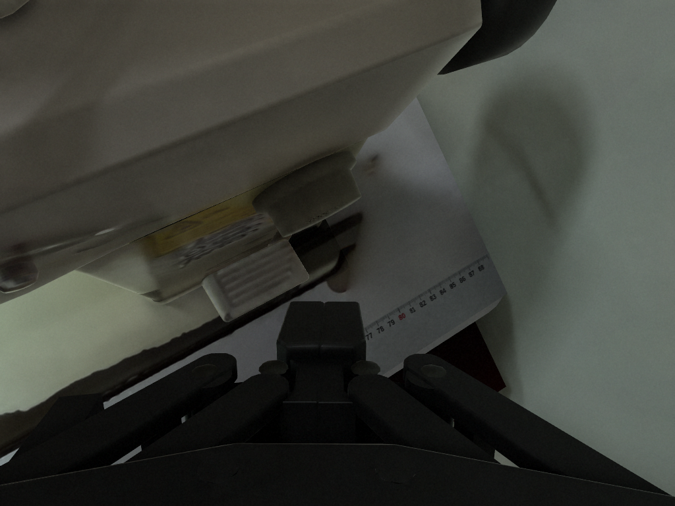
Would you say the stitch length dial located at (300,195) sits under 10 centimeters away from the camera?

No

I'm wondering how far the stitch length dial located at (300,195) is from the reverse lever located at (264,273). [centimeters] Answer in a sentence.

The reverse lever located at (264,273) and the stitch length dial located at (300,195) are 7.2 centimeters apart.

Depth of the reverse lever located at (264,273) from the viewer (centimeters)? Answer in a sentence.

From the viewpoint of this photo, the reverse lever located at (264,273) is 22.0 centimeters away.

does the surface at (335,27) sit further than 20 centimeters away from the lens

No

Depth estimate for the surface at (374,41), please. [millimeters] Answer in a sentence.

Measured from the camera, the surface at (374,41) is 97 millimeters away.

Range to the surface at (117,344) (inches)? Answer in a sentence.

From the lens, the surface at (117,344) is about 10.4 inches away.

